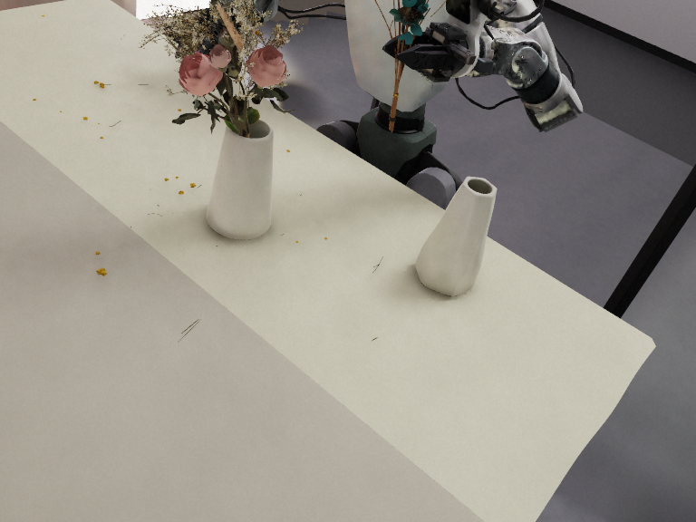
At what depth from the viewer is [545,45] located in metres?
0.94

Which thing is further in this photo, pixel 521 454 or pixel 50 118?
pixel 50 118

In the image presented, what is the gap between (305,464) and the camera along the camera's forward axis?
1.976 ft

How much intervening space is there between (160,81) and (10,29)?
0.931 ft

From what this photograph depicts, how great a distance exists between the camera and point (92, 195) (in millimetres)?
830

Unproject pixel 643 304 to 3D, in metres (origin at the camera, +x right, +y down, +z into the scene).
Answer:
(1.001, 0.149, 2.209)

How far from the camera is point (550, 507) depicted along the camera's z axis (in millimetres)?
1534

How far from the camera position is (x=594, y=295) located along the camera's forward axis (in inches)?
86.22

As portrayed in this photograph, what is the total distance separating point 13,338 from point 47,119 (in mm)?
421

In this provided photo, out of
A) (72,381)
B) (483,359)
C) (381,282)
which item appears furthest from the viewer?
(381,282)

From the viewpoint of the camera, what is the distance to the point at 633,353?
2.669ft

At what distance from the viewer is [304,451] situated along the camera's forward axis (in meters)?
0.61

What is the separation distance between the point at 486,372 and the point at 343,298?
186mm

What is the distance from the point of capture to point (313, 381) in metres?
0.68

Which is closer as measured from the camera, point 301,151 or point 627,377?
point 627,377

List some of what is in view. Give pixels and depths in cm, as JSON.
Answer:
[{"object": "flower bouquet", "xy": [412, 8], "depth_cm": 69.4}, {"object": "white vase", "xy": [452, 262], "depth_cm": 79.4}]

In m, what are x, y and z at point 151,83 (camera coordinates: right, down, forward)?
(-0.324, -0.292, 1.077)

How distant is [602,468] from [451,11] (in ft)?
4.29
